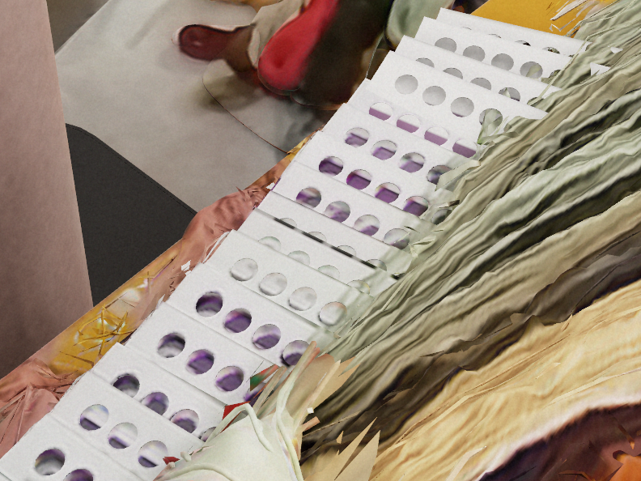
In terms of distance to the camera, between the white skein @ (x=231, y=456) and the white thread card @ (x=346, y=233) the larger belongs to the white thread card.
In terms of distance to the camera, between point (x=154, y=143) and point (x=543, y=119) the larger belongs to point (x=154, y=143).
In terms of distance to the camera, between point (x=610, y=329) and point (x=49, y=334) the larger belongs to point (x=49, y=334).
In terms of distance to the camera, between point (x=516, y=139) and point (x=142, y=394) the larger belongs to point (x=516, y=139).
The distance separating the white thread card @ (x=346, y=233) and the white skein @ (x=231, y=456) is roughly 13.6 cm.
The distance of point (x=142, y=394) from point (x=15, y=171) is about 16.9 cm.
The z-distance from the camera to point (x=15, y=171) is 60.3 cm.
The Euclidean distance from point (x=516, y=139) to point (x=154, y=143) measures 88.0 cm.
